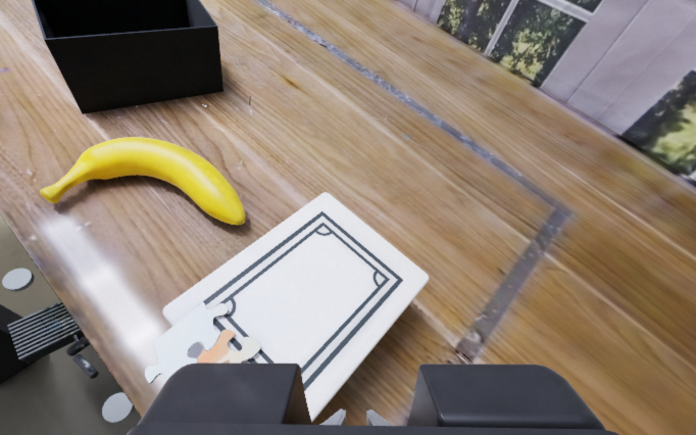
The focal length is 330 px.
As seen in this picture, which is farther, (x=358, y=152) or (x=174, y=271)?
(x=358, y=152)

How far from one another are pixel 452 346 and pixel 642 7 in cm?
56.2

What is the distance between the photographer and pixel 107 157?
0.958 ft

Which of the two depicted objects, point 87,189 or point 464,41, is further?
point 464,41

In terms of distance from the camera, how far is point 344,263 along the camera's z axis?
9.81 inches

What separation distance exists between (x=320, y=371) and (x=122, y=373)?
0.488 feet

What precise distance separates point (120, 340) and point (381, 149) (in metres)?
0.346

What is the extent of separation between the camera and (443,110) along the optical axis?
524mm

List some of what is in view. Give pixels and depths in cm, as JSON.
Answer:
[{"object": "black box", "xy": [95, 21], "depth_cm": 39.3}, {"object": "yellow banana", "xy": [203, 190], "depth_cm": 29.3}]

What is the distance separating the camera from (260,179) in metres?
0.357

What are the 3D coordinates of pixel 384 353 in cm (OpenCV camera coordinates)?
(2.9, 12.0, 27.3)

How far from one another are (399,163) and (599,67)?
1.330ft

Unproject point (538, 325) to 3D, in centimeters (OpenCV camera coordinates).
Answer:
(18.7, 11.1, 33.0)

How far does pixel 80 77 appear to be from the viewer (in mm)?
326

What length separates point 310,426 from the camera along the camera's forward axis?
0.117 feet

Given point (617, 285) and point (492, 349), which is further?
point (617, 285)

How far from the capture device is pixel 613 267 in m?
0.406

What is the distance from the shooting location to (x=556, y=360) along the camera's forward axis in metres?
0.310
